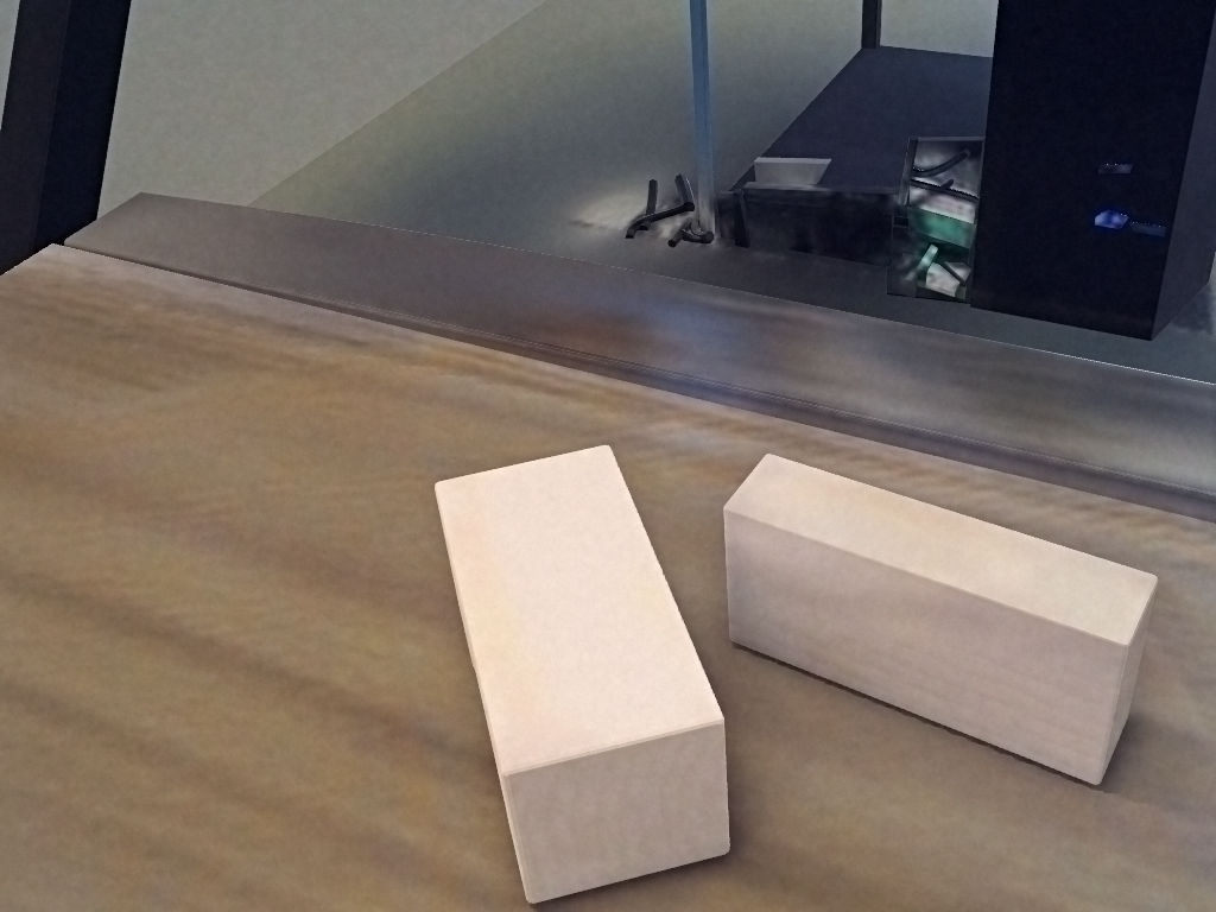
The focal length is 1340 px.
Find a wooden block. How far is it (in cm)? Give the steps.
Position in the image: (803, 553)
Edges: (725, 553), (1135, 683)
Size in pixels = √((1135 − 725)² + (683 − 553)²) = 430 px
Real size ≈ 6.1 cm
Depth = focal length × real size ÷ size in pixels = 1340 × 6.1 ÷ 430 = 19.0 cm
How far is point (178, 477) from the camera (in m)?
0.27
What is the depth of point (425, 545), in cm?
24.7
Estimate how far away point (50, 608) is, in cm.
24.2
